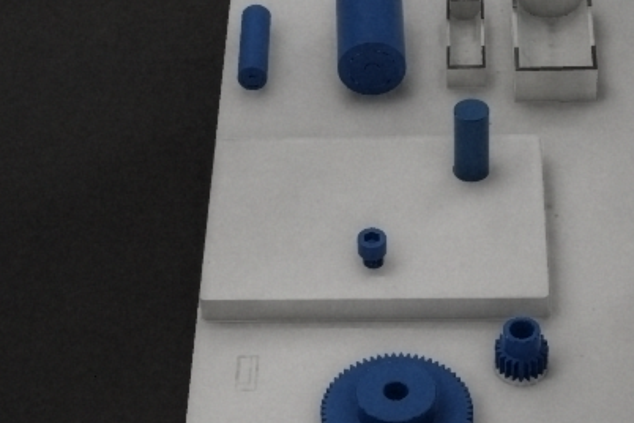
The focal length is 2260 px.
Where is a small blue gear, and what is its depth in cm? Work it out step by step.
Position in the image: (527, 360)
Opposite edges: (522, 317), (522, 380)
Size in the image = 380 - 317 = 63 px
Real size ≈ 2.6 cm
Depth = focal length * real size / size in the image = 2260 * 2.6 / 63 = 93.3 cm
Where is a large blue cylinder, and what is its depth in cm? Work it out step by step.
Position in the image: (379, 70)
Opposite edges: (336, 33), (403, 30)
Size in the image = sqrt((403 - 336)^2 + (33 - 30)^2) = 67 px
Real size ≈ 3.3 cm
Depth = focal length * real size / size in the image = 2260 * 3.3 / 67 = 111.3 cm
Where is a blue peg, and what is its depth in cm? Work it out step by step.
Position in the image: (472, 131)
Opposite edges: (471, 99), (471, 181)
Size in the image = 181 - 99 = 82 px
Real size ≈ 3.9 cm
Depth = focal length * real size / size in the image = 2260 * 3.9 / 82 = 107.5 cm
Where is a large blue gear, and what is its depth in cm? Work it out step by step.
Position in the image: (376, 408)
Opposite edges: (320, 416), (473, 416)
Size in the image = 473 - 320 = 153 px
Real size ≈ 6.3 cm
Depth = focal length * real size / size in the image = 2260 * 6.3 / 153 = 93.1 cm
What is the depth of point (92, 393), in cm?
97.1
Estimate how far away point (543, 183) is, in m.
1.019
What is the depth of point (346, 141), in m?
1.049
